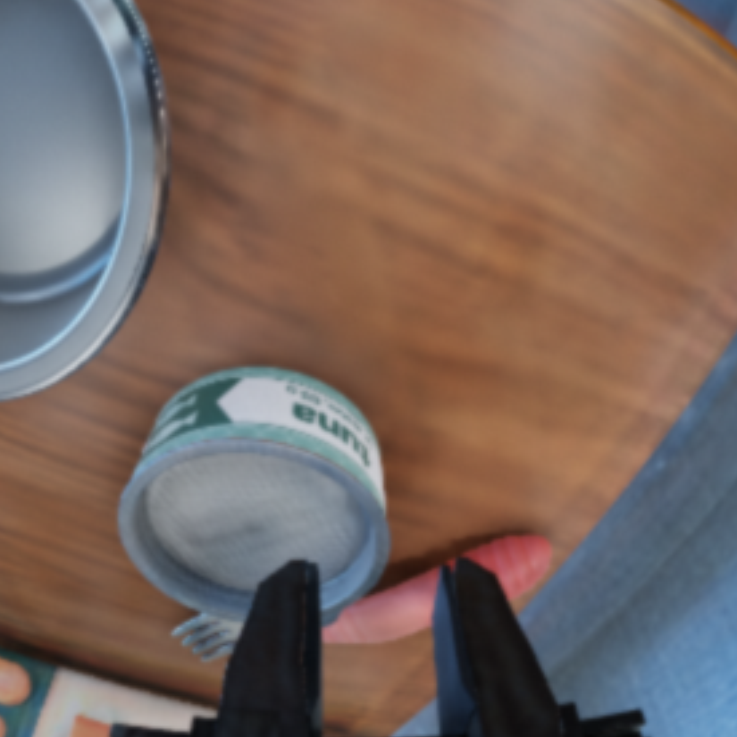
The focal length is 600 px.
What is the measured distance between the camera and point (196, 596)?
148 mm

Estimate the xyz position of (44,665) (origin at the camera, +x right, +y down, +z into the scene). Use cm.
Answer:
(-13.6, 12.8, 20.6)

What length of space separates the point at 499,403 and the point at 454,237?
0.048 m

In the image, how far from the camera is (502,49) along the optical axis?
0.111 meters

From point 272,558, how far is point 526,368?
0.268ft

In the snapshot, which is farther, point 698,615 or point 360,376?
point 698,615

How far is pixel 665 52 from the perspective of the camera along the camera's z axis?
111 millimetres

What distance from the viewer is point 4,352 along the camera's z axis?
10.8 cm

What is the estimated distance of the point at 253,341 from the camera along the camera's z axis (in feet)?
0.468

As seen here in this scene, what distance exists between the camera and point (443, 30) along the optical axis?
4.28 inches

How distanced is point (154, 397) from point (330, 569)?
0.212 feet

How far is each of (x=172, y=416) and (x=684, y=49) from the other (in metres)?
0.148

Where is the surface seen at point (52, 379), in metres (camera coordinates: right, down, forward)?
(-0.061, 0.002, 0.104)

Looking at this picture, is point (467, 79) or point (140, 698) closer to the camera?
point (467, 79)

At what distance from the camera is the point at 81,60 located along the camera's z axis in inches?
4.13

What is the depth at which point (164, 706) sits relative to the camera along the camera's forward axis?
216 mm

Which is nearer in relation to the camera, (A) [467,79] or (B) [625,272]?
(A) [467,79]
